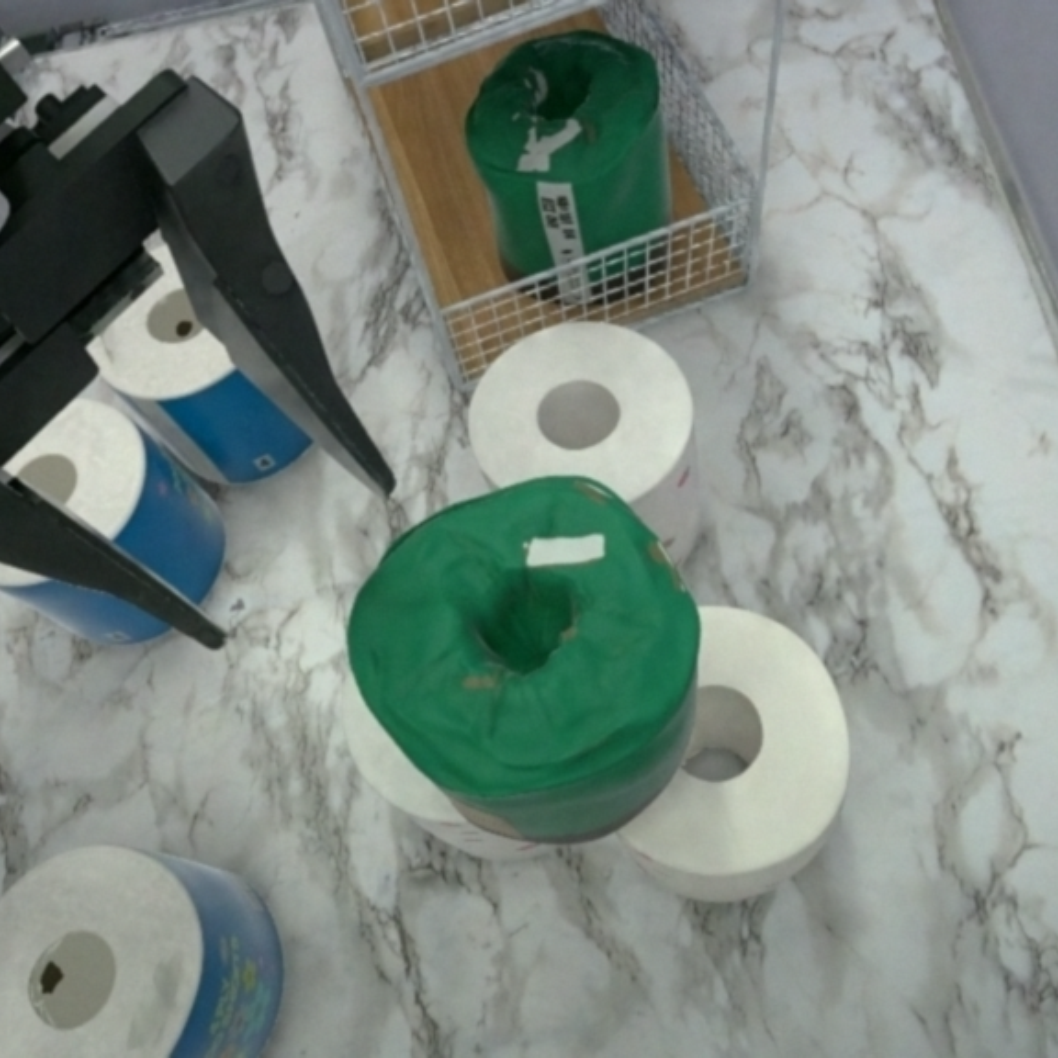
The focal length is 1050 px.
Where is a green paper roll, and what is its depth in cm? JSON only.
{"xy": [507, 697], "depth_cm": 32.4}
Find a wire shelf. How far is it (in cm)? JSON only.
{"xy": [419, 98], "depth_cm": 75.6}
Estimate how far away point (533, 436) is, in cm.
50.6
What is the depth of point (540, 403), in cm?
51.4
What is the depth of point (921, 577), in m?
0.564
